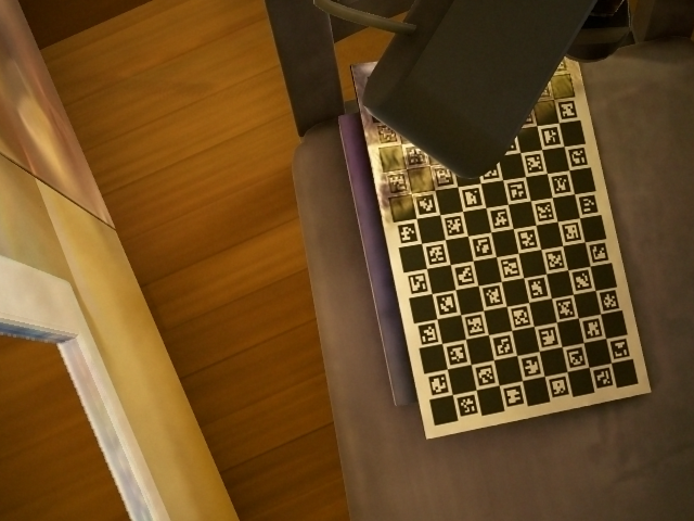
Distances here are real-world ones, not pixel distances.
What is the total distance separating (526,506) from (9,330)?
1.497 ft

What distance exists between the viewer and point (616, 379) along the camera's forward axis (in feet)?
3.411

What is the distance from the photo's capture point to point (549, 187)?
1.048 metres

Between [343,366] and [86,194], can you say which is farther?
[86,194]

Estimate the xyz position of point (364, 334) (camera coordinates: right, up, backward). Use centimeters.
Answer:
(1.4, -5.8, -105.8)

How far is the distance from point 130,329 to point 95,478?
521mm

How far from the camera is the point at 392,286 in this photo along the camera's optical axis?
3.312 ft

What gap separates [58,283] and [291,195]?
0.654 m

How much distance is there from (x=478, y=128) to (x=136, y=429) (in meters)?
0.757

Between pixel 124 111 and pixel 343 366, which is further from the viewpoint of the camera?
pixel 124 111

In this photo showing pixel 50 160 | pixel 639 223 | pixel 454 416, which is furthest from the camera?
pixel 50 160

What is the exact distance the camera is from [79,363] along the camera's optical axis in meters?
0.912

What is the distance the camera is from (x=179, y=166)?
61.17 inches

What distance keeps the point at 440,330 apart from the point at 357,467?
13.2 cm

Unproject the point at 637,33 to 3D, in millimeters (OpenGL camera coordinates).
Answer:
(234, 183, -1103)

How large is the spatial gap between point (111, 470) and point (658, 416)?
0.430 metres

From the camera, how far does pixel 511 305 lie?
102.3cm

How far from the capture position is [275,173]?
5.088ft

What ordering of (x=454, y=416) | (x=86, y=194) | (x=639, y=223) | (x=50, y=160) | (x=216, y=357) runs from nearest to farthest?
(x=454, y=416) → (x=639, y=223) → (x=50, y=160) → (x=86, y=194) → (x=216, y=357)

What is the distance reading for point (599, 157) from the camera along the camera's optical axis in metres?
1.066

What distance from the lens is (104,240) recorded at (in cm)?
141.8

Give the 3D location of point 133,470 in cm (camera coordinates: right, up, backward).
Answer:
(-14.2, -14.0, -90.6)

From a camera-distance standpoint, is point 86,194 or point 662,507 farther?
point 86,194
